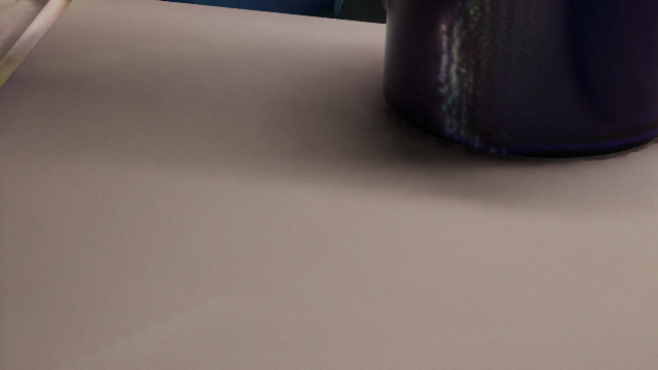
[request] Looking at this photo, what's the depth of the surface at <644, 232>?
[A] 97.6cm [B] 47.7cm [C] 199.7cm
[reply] [A] 97.6cm
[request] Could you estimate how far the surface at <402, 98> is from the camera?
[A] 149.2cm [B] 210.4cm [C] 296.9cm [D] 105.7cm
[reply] [D] 105.7cm
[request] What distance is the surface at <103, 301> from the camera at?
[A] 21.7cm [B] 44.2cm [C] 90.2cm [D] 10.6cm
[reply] [C] 90.2cm
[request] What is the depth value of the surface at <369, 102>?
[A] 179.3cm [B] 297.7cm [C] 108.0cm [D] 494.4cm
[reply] [C] 108.0cm
